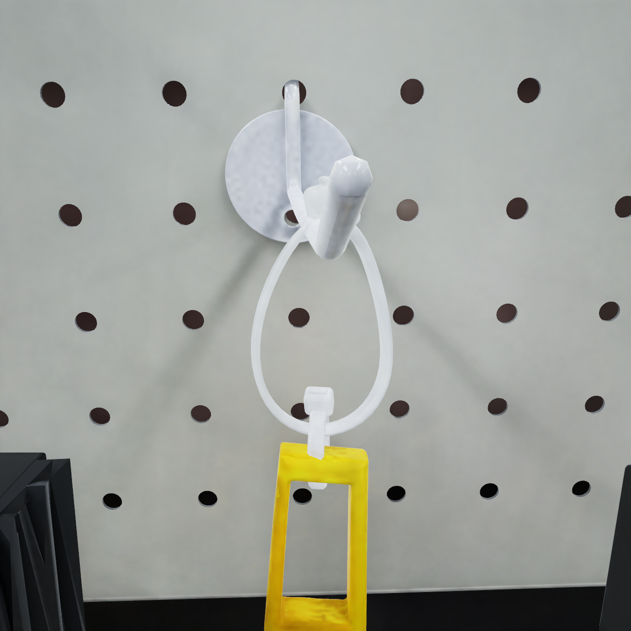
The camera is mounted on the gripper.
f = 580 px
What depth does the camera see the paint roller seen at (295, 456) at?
From where the picture was taken, the paint roller seen at (295, 456) is about 3.3in away.
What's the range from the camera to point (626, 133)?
From where the picture was taken, point (626, 133) is about 5.8in away.
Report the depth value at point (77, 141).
Measured from the camera, point (77, 141) is 5.6in away.
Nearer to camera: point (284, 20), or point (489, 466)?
In the comparison between point (284, 20) and point (489, 466), the closer to the camera is point (284, 20).
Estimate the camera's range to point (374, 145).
Relative to the camera, point (374, 145) sits at a depth of 5.7in.
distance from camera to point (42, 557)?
Along the camera's viewing axis, point (42, 557) is 2.7in out.
